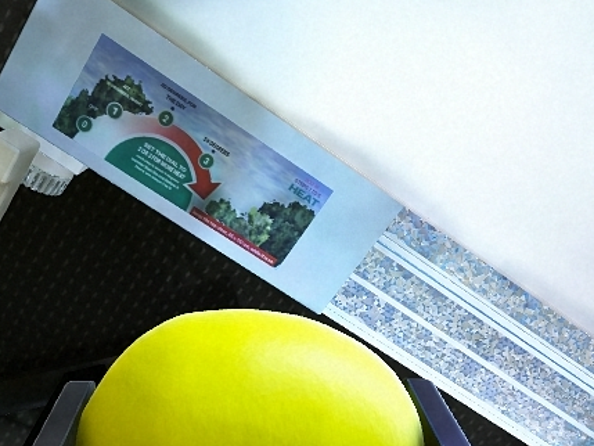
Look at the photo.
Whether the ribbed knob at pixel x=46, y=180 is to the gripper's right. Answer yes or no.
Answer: No
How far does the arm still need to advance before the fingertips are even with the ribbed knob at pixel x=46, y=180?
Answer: Around 0.335 m to go.
